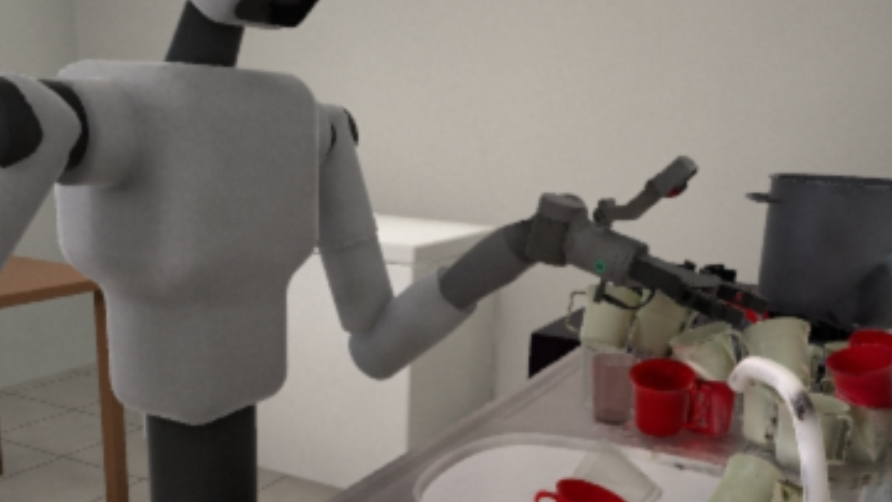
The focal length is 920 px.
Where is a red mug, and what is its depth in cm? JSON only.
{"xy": [653, 384], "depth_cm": 130.2}
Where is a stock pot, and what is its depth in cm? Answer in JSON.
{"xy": [880, 233], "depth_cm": 154.6}
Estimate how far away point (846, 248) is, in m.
1.569
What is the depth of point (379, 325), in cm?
126.2
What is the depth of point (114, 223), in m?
0.934
